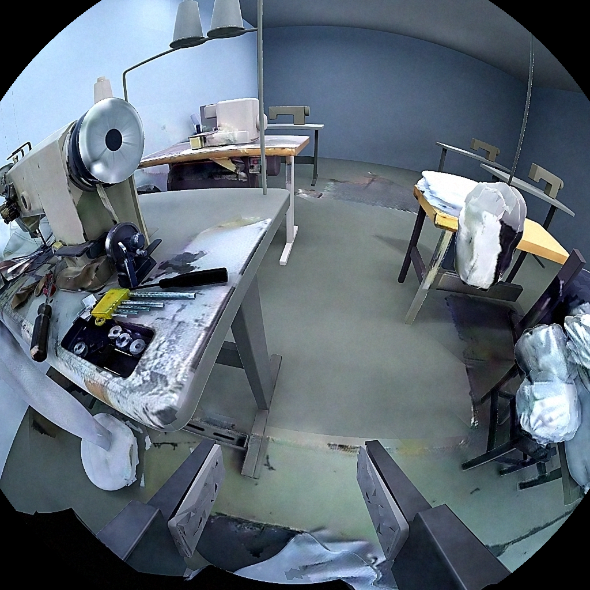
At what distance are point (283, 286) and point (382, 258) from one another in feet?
2.615

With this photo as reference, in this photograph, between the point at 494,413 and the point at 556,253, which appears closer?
the point at 494,413

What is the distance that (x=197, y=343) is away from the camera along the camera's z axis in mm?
238

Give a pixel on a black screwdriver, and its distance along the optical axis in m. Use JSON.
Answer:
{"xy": [220, 272], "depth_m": 0.296}

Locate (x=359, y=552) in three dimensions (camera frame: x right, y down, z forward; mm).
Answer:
(229, 912, 487)

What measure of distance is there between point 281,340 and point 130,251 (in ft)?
3.162

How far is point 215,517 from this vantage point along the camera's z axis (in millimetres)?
577

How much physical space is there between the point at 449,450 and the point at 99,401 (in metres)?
1.667

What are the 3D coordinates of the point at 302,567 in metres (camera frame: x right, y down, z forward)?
(0.025, 0.893, 0.430)

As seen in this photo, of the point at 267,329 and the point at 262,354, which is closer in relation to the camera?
the point at 262,354

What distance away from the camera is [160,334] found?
0.801 ft

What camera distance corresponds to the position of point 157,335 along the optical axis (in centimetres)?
24.3

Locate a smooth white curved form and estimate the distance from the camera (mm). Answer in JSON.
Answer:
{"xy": [85, 428], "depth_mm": 477}

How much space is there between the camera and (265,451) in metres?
0.806

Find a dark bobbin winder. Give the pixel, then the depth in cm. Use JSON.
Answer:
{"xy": [119, 252], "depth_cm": 30.6}

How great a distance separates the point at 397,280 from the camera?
61.08 inches

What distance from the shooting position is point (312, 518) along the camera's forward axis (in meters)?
0.606

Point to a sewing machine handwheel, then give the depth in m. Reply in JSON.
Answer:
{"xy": [103, 161], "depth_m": 0.221}

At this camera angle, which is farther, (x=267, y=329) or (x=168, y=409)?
(x=267, y=329)

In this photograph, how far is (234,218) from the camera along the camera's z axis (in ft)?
1.478

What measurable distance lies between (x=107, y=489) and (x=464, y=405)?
159.4 cm
